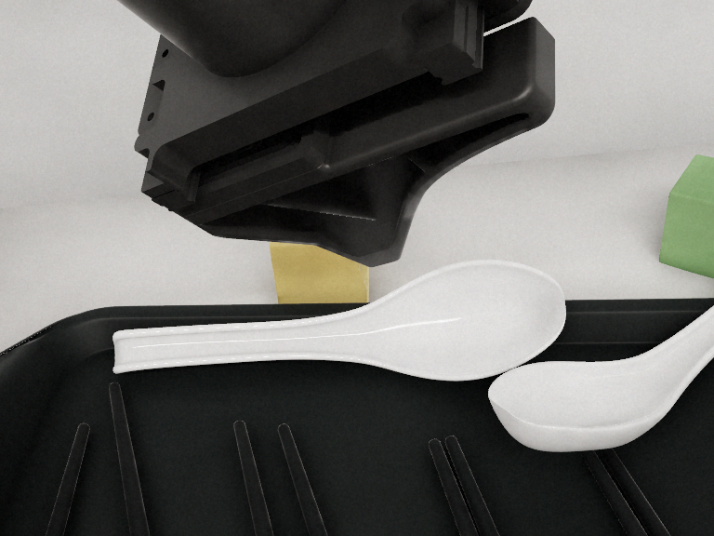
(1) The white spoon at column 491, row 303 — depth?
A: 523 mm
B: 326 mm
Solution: B
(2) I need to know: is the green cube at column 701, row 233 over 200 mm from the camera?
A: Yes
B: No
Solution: A
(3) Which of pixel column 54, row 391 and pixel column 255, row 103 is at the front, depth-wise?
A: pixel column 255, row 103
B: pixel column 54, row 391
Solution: A
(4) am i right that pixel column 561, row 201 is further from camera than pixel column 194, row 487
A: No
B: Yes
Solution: B
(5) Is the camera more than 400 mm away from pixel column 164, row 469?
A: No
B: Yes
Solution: A
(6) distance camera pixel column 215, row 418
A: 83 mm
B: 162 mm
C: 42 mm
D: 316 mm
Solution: D
